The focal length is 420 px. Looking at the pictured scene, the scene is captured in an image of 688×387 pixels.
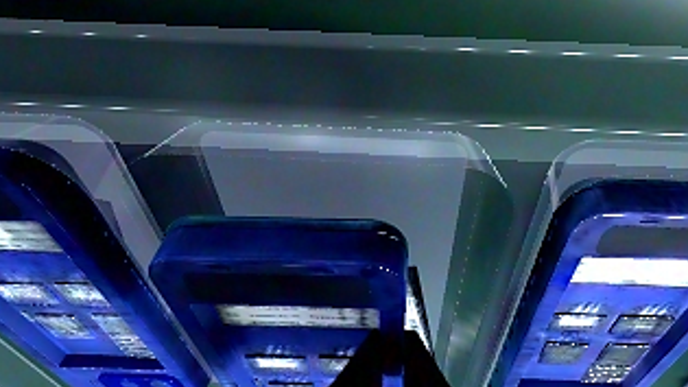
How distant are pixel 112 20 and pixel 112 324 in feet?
0.353

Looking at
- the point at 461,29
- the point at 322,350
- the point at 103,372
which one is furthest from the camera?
the point at 103,372

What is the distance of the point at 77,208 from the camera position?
121 millimetres

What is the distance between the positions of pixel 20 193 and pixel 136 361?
0.092 metres

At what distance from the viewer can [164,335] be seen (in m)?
0.158

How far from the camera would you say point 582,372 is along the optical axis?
5.73 inches

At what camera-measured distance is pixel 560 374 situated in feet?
0.487

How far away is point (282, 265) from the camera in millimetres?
85

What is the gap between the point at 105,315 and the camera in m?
0.154

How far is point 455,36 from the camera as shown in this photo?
0.084 metres

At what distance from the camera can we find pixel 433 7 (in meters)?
0.082

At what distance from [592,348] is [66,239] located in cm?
16.5

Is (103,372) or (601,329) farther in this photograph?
(103,372)

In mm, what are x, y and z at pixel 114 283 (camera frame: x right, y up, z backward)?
(-65, -28, -134)

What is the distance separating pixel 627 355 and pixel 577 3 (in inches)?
4.82

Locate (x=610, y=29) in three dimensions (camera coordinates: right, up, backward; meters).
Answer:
(0.053, 0.032, -0.078)

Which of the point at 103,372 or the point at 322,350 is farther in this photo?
the point at 103,372
